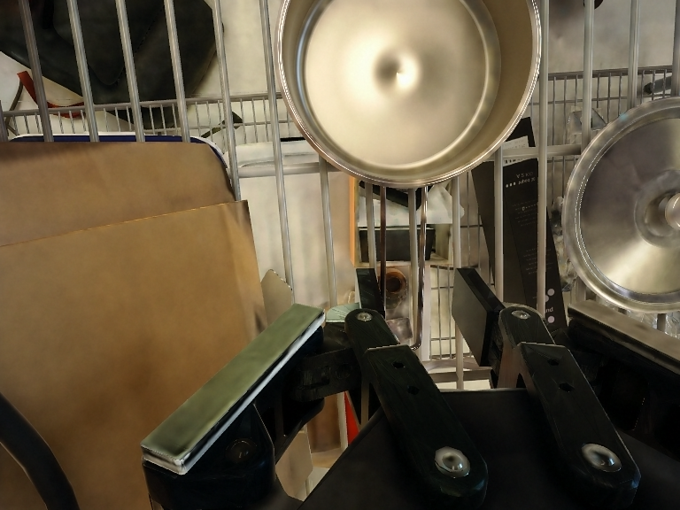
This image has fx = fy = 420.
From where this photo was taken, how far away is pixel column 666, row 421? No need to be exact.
The image puts pixel column 666, row 421 at a depth of 0.11 meters.
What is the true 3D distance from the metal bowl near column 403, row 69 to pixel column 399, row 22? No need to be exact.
A straight line from the metal bowl near column 403, row 69 to pixel column 399, row 22 would be 0.02 meters long.
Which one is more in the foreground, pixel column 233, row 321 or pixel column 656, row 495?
Of pixel column 233, row 321 and pixel column 656, row 495, nearest the camera position is pixel column 656, row 495.
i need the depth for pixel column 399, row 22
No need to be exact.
The image puts pixel column 399, row 22 at a depth of 0.18 meters.
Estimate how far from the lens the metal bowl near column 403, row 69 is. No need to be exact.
The camera is separated from the metal bowl near column 403, row 69 by 0.18 meters.
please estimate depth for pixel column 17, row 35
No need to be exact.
From where the picture was taken, pixel column 17, row 35 is about 0.71 meters away.
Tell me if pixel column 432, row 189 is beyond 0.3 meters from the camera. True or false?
True
